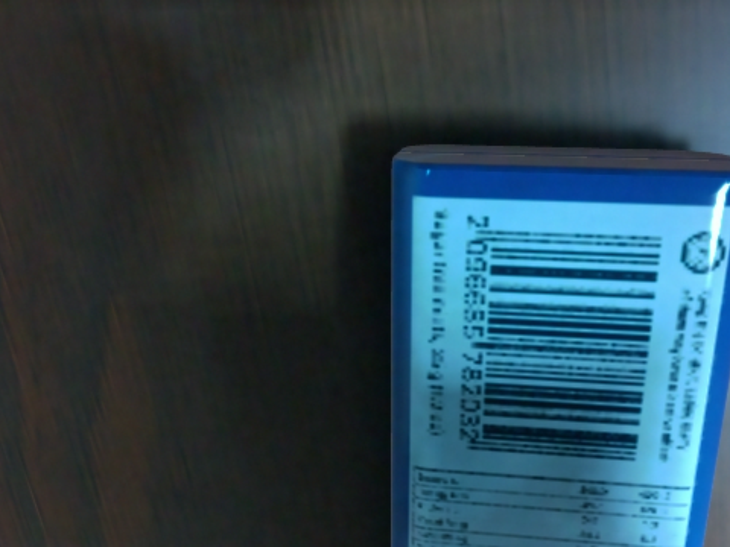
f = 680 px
Depth check: is pixel (195, 155) in front of the mint box at (575, 385) from the camera's point of view? Reply YES or NO.
Answer:
NO.
Depth check: is pixel (593, 205) in front of pixel (323, 35) from the camera's point of view? Reply YES or NO.
Answer:
YES.
Depth check: is pixel (373, 376) in front of pixel (403, 237) from the camera's point of view? Reply YES or NO.
Answer:
NO.
Give the depth of pixel (536, 505) relative to the camera. Report lengths in inches. Round it.
Answer:
3
Quick one: depth of pixel (414, 412)? Report lengths in inches. Round it.
Answer:
3
